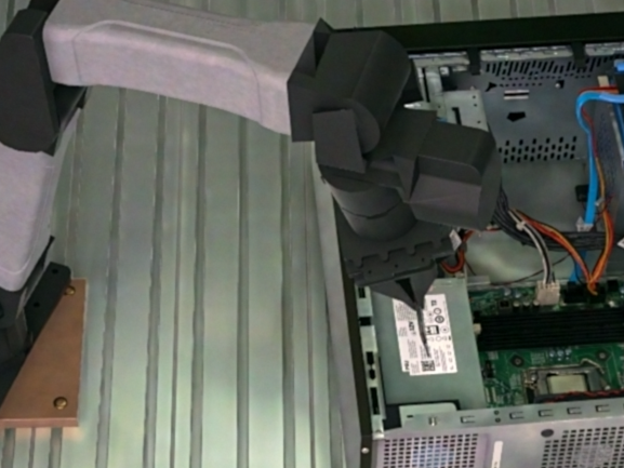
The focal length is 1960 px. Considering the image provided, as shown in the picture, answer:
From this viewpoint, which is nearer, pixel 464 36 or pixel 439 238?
pixel 439 238

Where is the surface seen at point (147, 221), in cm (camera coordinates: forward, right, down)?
(184.6, -15.4, -1.2)

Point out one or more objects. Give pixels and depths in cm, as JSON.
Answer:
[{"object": "blue data cable", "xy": [591, 195], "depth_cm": 178.6}]

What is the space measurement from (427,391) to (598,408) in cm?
13.2

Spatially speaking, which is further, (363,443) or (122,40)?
(363,443)

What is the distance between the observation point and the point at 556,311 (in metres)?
1.748

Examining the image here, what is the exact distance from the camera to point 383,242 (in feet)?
4.717

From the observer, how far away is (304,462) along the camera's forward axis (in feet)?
5.499

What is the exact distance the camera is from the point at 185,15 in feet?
4.381

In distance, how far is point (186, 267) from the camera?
1.811m

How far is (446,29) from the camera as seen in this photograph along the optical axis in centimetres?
176.2

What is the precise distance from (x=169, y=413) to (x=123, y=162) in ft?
0.973

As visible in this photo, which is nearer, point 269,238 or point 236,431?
point 236,431

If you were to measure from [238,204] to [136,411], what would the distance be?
250 mm

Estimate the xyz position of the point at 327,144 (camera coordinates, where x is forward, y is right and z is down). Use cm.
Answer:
(130.9, 1.0, -6.0)

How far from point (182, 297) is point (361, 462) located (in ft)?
1.112

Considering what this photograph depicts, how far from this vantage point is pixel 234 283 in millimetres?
1799

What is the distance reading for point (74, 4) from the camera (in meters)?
1.349
